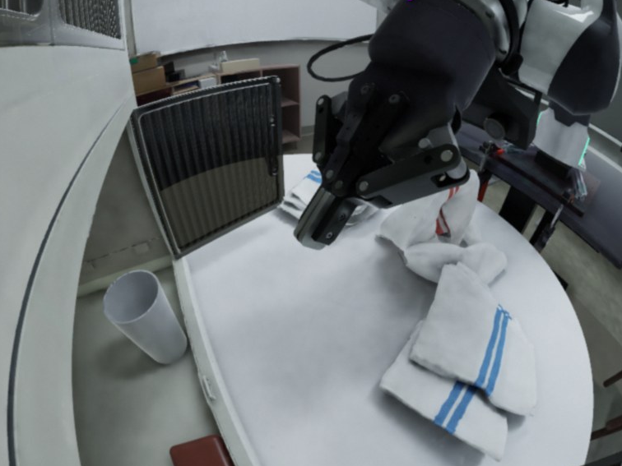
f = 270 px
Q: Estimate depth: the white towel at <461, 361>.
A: Estimated at 0.230 meters.
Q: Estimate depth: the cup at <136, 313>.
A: Estimated at 0.258 meters.
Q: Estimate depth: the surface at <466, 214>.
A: Estimated at 0.382 meters.
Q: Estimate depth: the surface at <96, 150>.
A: Estimated at 0.089 meters.
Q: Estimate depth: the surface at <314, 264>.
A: Estimated at 0.402 meters.
